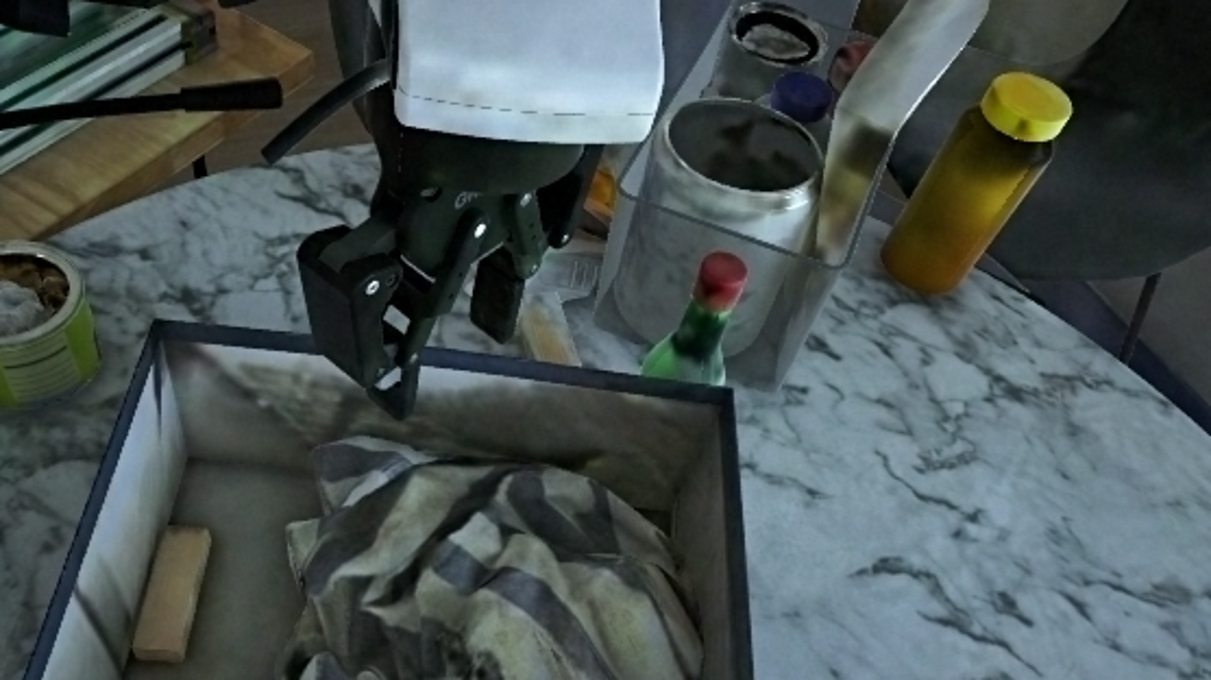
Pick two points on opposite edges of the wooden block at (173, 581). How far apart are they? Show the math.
Real size ≈ 7.6 cm
Opposite edges: (155, 660), (187, 527)
Size in the image = √((187 − 155)² + (660 − 527)²) = 137 px
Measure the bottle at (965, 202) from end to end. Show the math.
Real size ≈ 13.5 cm
Opposite edges: (912, 289), (1007, 135)
Size in the image = √((1007 − 912)² + (289 − 135)²) = 181 px
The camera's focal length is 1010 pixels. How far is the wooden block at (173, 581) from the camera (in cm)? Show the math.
Distance = focal length × real size / size in the image = 1010 × 7.6 / 137 = 56.0 cm
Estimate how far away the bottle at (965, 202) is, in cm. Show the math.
Distance = focal length × real size / size in the image = 1010 × 13.5 / 181 = 75.3 cm
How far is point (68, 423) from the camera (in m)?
0.619
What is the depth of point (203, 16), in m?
0.860
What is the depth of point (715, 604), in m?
0.507
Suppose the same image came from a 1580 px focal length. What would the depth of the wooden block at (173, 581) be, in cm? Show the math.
Distance = focal length × real size / size in the image = 1580 × 7.6 / 137 = 87.6 cm
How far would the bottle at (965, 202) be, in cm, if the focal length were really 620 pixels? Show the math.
Distance = focal length × real size / size in the image = 620 × 13.5 / 181 = 46.2 cm
